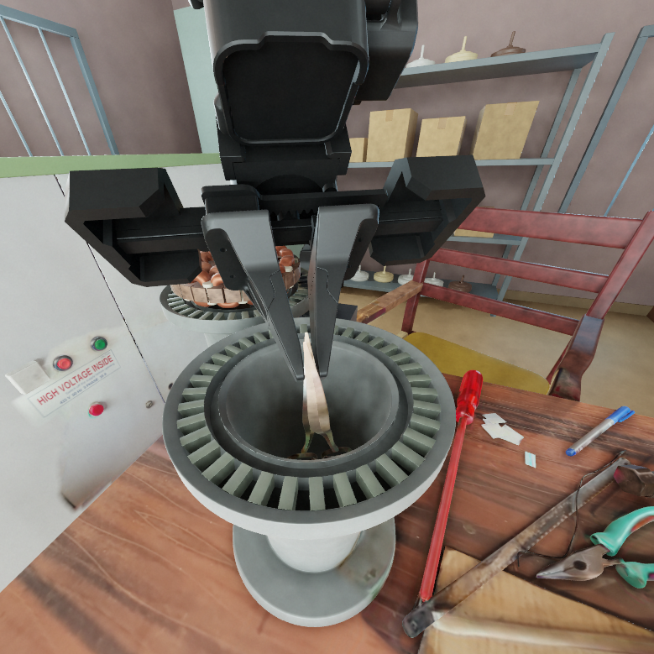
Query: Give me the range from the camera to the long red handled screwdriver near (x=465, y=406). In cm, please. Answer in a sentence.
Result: The long red handled screwdriver near (x=465, y=406) lies at roughly 35.0 cm from the camera.
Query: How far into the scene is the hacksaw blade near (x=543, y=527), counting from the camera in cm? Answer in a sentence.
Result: The range from the camera to the hacksaw blade near (x=543, y=527) is 24.2 cm.
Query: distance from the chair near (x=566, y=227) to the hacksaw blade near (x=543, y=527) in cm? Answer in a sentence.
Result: A straight line from the chair near (x=566, y=227) to the hacksaw blade near (x=543, y=527) would be 82.0 cm long.
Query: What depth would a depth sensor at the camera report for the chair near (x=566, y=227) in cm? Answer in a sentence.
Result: The estimated depth of the chair near (x=566, y=227) from the camera is 80.7 cm.
